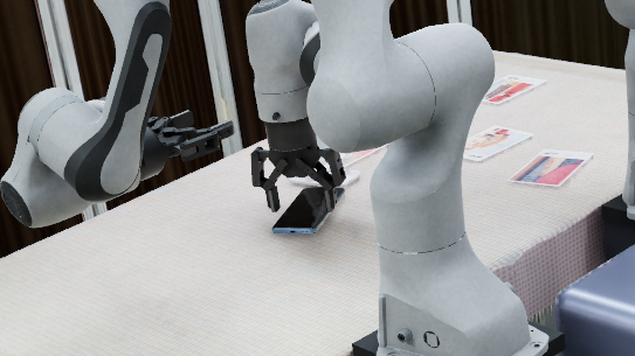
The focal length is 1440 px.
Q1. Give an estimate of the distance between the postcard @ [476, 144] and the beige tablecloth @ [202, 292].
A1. about 2.0 ft

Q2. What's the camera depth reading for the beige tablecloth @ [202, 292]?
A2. about 6.8 ft

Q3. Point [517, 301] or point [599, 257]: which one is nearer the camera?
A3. point [517, 301]

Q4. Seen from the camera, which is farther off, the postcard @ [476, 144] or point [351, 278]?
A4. the postcard @ [476, 144]

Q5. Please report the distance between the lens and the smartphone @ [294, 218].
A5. about 7.4 ft

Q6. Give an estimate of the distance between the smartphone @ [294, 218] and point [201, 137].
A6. about 1.1 ft

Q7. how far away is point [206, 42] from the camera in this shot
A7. about 10.8 ft

